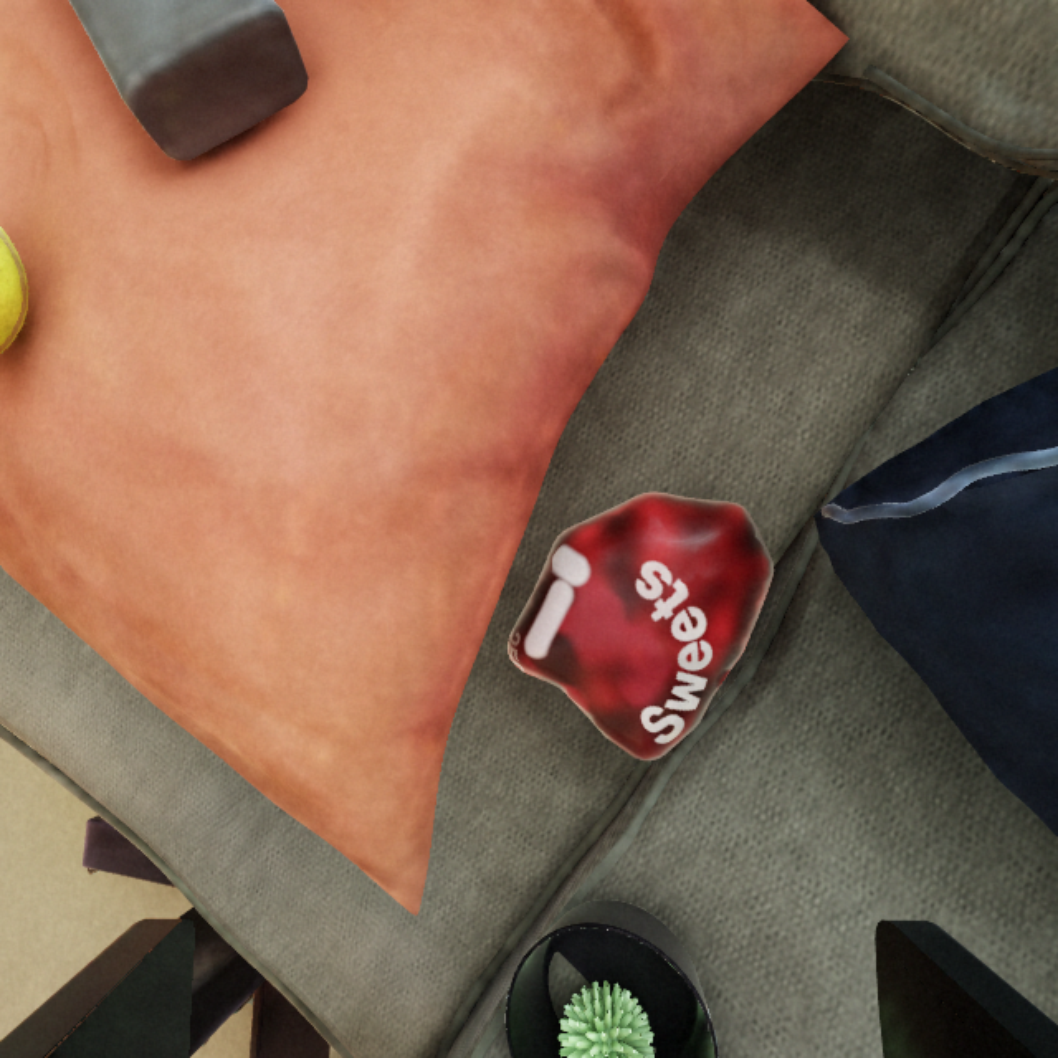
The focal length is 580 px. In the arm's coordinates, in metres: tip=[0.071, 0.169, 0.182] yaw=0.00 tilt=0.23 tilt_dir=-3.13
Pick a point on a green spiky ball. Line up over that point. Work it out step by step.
Green spiky ball: at (599, 1012)
Spot straight below the gripper: (618, 710)
Gap right in the image ≈ -0.012 m
Gap up in the image ≈ -0.132 m
Image right, in the arm's axes = (cos(yaw), sin(yaw)) = (cos(0.00), sin(0.00)) = (1.000, 0.000)
Image up, in the arm's axes = (-sin(yaw), cos(yaw)) = (0.000, 1.000)
Move = gap right × image right + gap up × image up = -0.012 × (1.000, 0.000) + (-0.132) × (0.000, 1.000) = (-0.012, -0.132) m
Target = tip + move = (0.071, 0.169) + (-0.012, -0.132) = (0.059, 0.037) m
Length of the move = √((-0.012)² + (-0.132)²) = 0.133 m
Lined up before the move (within 0.02 m)? 0.133 ≥ 0.02, so no
